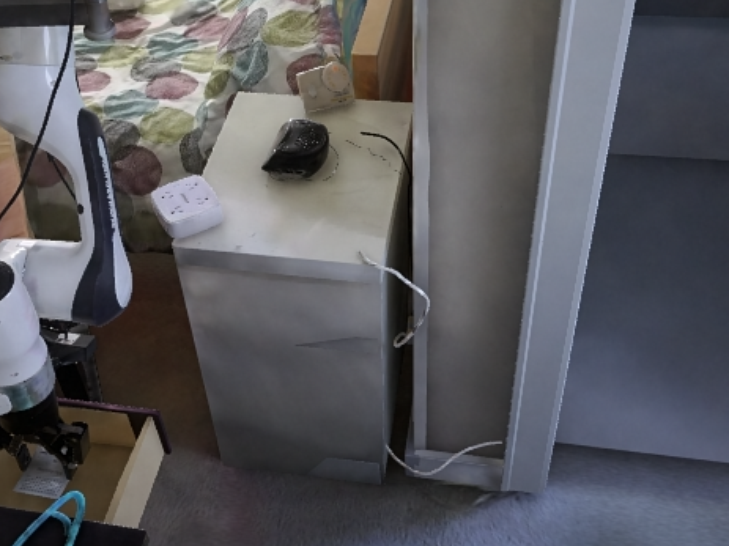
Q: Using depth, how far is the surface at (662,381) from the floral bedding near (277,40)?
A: 3.8 ft
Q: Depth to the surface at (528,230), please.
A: 4.8 ft
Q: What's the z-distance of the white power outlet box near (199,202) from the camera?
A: 5.1 ft
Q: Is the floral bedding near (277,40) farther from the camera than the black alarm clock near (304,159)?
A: yep
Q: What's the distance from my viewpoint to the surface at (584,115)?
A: 4.2 ft
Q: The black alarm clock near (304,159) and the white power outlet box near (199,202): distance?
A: 0.7 ft
